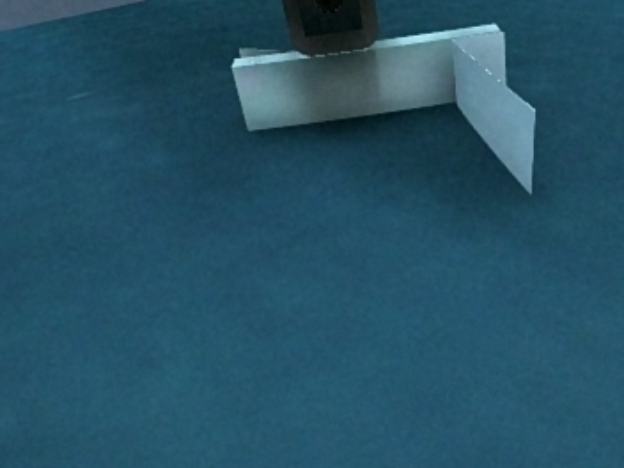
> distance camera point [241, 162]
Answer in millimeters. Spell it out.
One hundred seventy-three millimetres.
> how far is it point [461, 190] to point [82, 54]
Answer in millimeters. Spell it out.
Two hundred eighteen millimetres.
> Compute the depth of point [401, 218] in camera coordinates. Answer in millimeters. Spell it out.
One hundred thirty-four millimetres.
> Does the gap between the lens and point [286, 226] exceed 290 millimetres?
No.
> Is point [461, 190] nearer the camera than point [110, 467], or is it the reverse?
Point [110, 467].
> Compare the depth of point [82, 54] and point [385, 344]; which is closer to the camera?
Point [385, 344].
